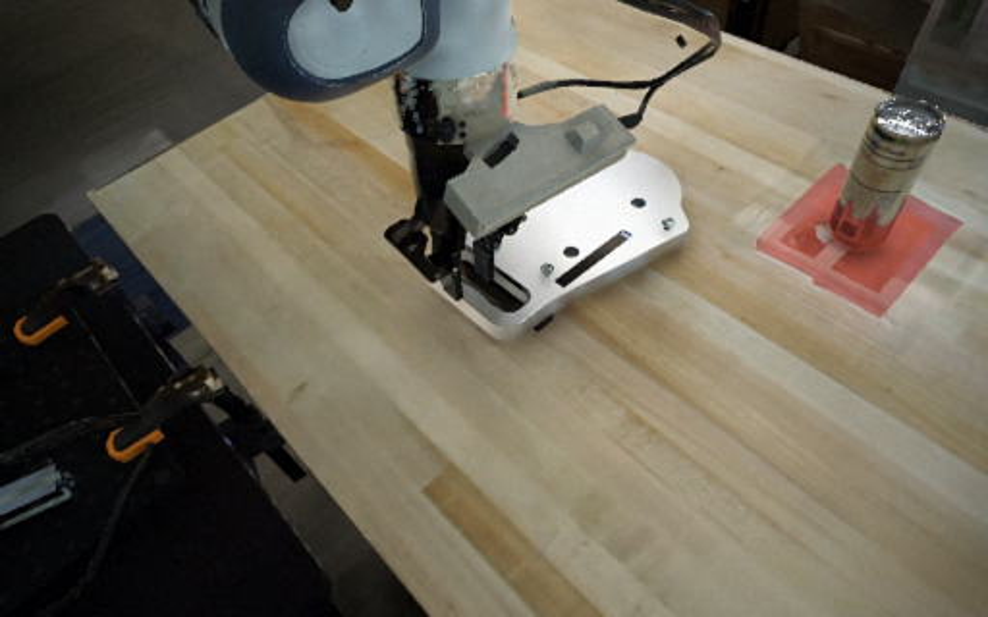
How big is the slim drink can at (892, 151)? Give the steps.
Actual size: about 13.7 cm
Opposite edges: (845, 246), (918, 100)
Size in pixels = sqrt((918 - 845)^2 + (246 - 100)^2) = 163 px
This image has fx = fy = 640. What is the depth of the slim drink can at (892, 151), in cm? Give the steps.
Distance from the camera = focal length * actual size / size in pixels = 640 * 13.7 / 163 = 53.8 cm
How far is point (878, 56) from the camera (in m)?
1.516
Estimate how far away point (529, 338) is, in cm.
59.5
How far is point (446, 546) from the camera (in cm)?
48.8
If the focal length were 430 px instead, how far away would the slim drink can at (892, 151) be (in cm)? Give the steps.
Distance from the camera = focal length * actual size / size in pixels = 430 * 13.7 / 163 = 36.1 cm
